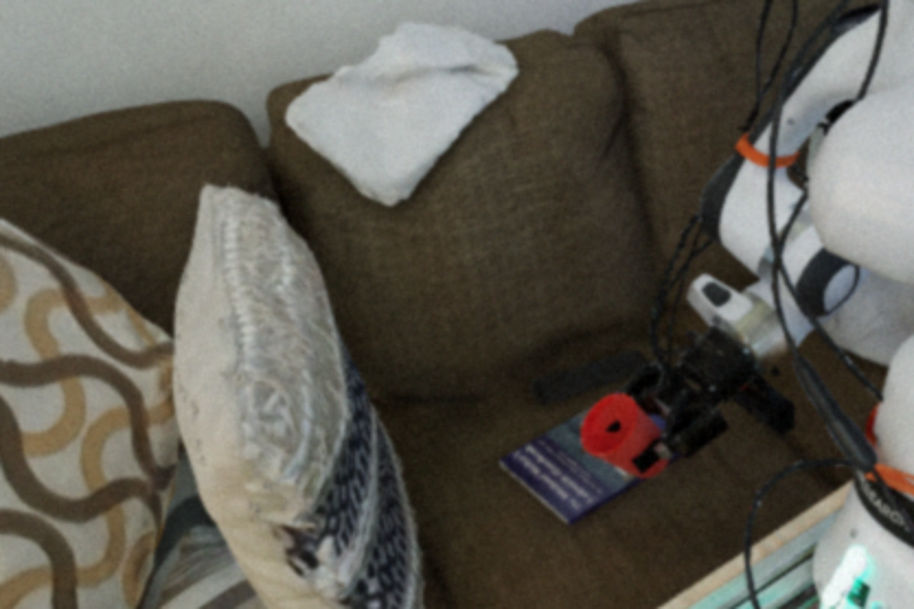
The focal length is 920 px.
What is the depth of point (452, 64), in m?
1.286
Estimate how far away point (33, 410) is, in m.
0.812
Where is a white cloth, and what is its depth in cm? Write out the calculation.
Position in the image: (380, 121)
Opposite edges: (367, 59), (455, 140)
Apparent span = sqrt((455 - 367)^2 + (140 - 59)^2) = 120 px
Actual span ≈ 16.9 cm
Depth = focal length * actual span / apparent span = 920 * 16.9 / 120 = 129.6 cm
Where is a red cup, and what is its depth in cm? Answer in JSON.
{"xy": [634, 432], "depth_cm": 97.6}
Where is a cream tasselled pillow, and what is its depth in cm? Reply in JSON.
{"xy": [246, 441], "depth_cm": 69.9}
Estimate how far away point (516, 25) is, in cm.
154.6
